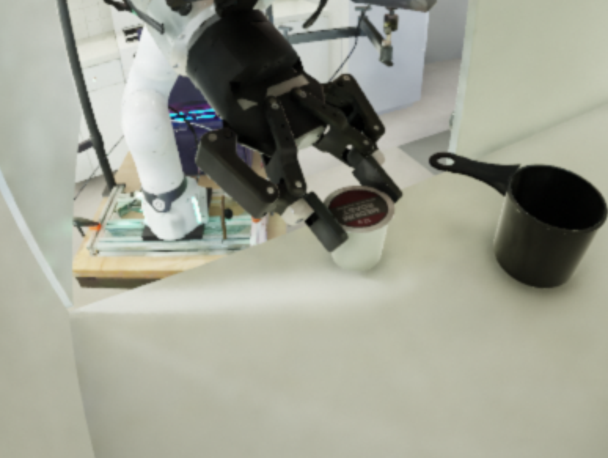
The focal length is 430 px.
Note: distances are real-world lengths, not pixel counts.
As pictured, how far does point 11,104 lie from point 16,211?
0.09 meters

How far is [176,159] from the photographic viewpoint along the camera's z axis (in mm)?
989

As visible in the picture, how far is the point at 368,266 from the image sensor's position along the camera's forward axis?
0.985 feet

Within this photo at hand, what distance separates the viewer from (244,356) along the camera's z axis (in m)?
0.26

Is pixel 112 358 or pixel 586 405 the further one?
pixel 112 358

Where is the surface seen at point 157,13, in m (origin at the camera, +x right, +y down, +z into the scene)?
(-0.111, -0.153, 0.274)

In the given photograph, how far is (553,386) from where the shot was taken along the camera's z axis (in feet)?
0.72

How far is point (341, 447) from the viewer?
21.0 centimetres

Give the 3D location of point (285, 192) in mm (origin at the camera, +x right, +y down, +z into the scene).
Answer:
(-12, -22, 263)

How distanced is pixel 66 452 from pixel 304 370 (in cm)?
14.2

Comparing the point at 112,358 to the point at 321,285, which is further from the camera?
the point at 321,285

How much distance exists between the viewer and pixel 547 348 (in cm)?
23.9

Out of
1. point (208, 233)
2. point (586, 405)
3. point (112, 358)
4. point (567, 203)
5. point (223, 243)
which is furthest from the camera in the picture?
point (208, 233)

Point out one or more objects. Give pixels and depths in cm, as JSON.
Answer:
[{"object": "black scoop", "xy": [556, 230], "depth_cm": 23.4}]

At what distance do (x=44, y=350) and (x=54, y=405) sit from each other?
0.03 meters

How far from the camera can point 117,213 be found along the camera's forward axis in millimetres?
1222

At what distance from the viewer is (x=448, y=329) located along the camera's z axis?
0.26m

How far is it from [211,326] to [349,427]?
0.361ft
